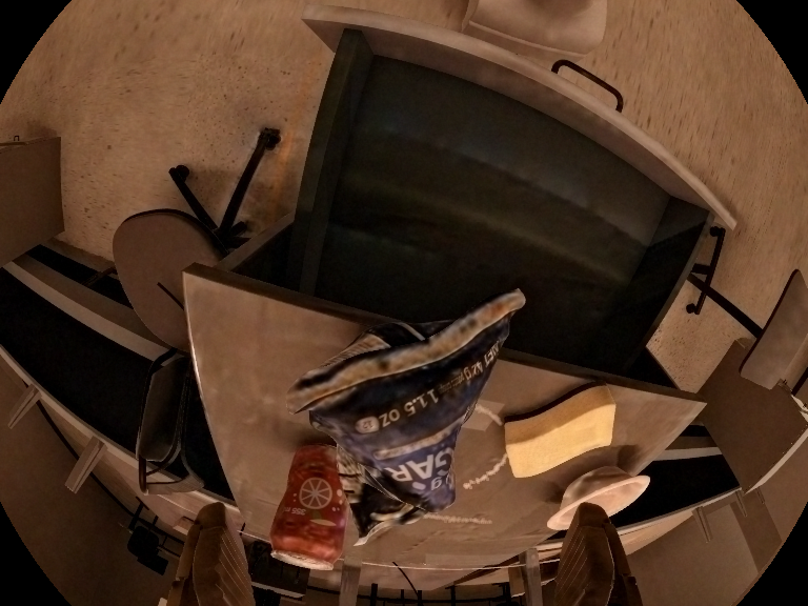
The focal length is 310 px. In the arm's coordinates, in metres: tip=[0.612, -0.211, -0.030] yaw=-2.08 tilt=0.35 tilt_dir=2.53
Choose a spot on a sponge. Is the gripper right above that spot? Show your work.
Sponge: pixel (551, 440)
Going straight down, the gripper lands at: (406, 445)
Offset right in the picture ≈ 0.126 m
Offset up in the picture ≈ -0.090 m
Picture right, in the arm's axes = (cos(yaw), sin(yaw)) = (cos(-2.08), sin(-2.08)) = (-0.487, -0.873)
Picture up, in the arm's axes = (-sin(yaw), cos(yaw)) = (0.873, -0.487)
Move = offset right · picture right + offset up · picture up = 0.126 · (-0.487, -0.873) + (-0.090) · (0.873, -0.487) = (-0.140, -0.066) m
Target = tip + move = (0.612, -0.211) + (-0.140, -0.066) = (0.472, -0.277) m
Length of the move = √((-0.140)² + (-0.066)²) = 0.155 m
Lined up (within 0.02 m)? 0.155 ≥ 0.02, so no
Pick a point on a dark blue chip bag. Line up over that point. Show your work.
Dark blue chip bag: pixel (409, 388)
Going straight down, the gripper lands at: (406, 445)
Offset right in the picture ≈ 0.001 m
Offset up in the picture ≈ 0.020 m
Picture right, in the arm's axes = (cos(yaw), sin(yaw)) = (cos(-2.08), sin(-2.08)) = (-0.487, -0.873)
Picture up, in the arm's axes = (-sin(yaw), cos(yaw)) = (0.873, -0.487)
Move = offset right · picture right + offset up · picture up = 0.001 · (-0.487, -0.873) + 0.020 · (0.873, -0.487) = (0.017, -0.011) m
Target = tip + move = (0.612, -0.211) + (0.017, -0.011) = (0.629, -0.222) m
Length of the move = √(0.017² + (-0.011)²) = 0.02025 m
Lined up to begin with (within 0.02 m)? 0.02025 ≥ 0.02, so no
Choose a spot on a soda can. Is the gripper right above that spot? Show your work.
Soda can: pixel (317, 493)
Going straight down, the gripper lands at: (406, 445)
Offset right in the picture ≈ -0.077 m
Offset up in the picture ≈ -0.129 m
Picture right, in the arm's axes = (cos(yaw), sin(yaw)) = (cos(-2.08), sin(-2.08)) = (-0.487, -0.873)
Picture up, in the arm's axes = (-sin(yaw), cos(yaw)) = (0.873, -0.487)
Move = offset right · picture right + offset up · picture up = -0.077 · (-0.487, -0.873) + (-0.129) · (0.873, -0.487) = (-0.075, 0.130) m
Target = tip + move = (0.612, -0.211) + (-0.075, 0.130) = (0.537, -0.081) m
Length of the move = √((-0.075)² + 0.130²) = 0.150 m
Lined up (within 0.02 m)? 0.150 ≥ 0.02, so no
